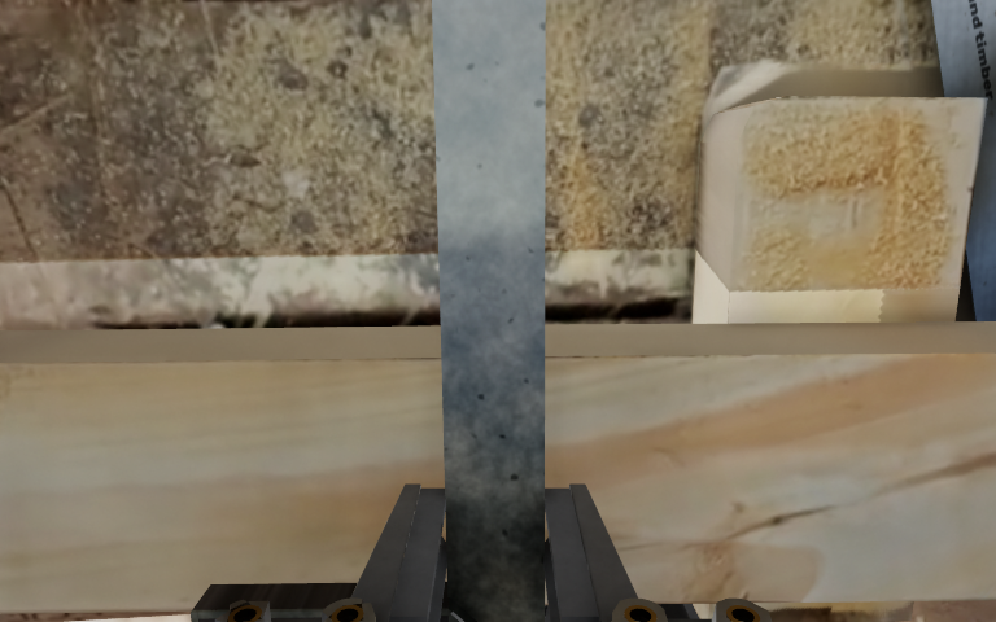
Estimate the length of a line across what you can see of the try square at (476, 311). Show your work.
Real size ≈ 2.7 cm
Endpoints: (439, 311), (544, 311)
Size in pixels = 544 - 439 = 105 px
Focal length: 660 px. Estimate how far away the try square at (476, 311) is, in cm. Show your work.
Distance from the camera = focal length · real size / size in pixels = 660 · 2.7 / 105 = 17.0 cm
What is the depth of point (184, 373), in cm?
22.9
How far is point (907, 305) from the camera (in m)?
0.276
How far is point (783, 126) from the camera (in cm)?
25.8
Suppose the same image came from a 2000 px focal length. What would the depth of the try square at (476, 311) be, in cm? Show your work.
Distance from the camera = focal length · real size / size in pixels = 2000 · 2.7 / 105 = 51.4 cm
